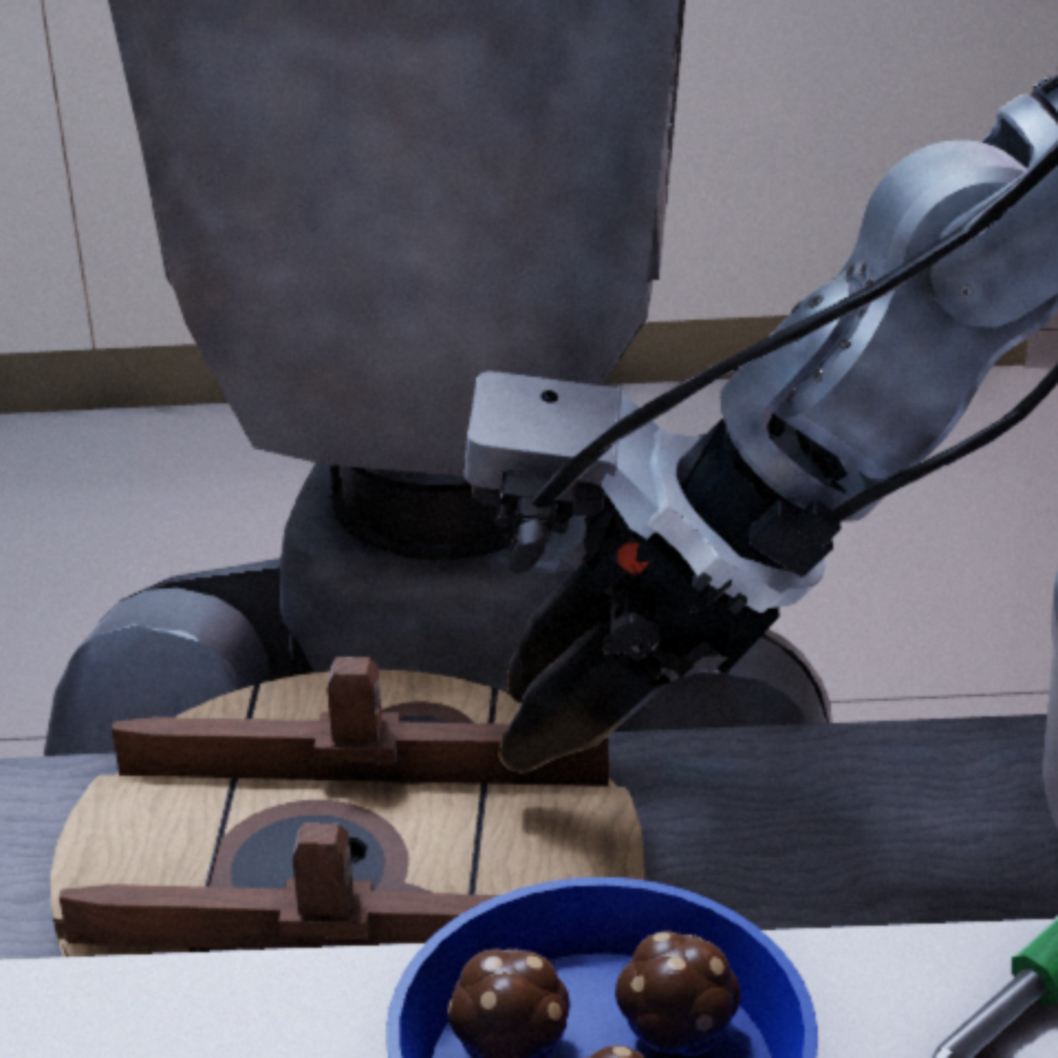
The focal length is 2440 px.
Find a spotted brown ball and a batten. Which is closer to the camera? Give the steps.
Spotted brown ball: at (668, 975), depth ~ 59.8 cm
Batten: at (190, 754), depth ~ 85.5 cm
Comparison: 59.8 < 85.5
Closer to the camera: spotted brown ball
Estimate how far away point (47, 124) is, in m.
2.27
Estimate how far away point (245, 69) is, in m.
0.83
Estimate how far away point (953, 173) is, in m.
0.71
